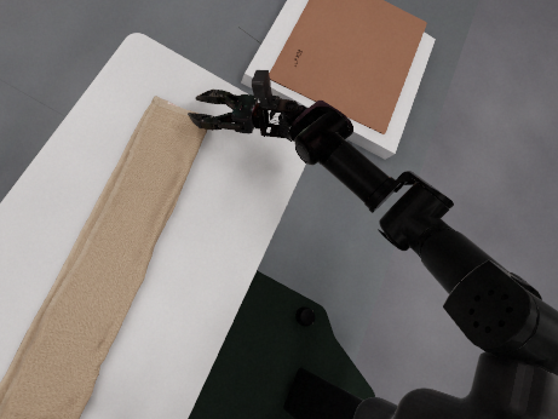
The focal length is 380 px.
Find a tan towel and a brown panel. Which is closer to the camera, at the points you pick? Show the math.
Tan towel: pixel (111, 233), depth ≈ 88.0 cm
Brown panel: pixel (363, 30), depth ≈ 209.1 cm
Compare the depths: 88.0 < 209.1
Closer: tan towel
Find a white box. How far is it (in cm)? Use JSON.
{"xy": [398, 120], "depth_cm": 199.1}
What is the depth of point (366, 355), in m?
1.73
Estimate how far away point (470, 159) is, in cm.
213.6
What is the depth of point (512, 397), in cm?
40.3
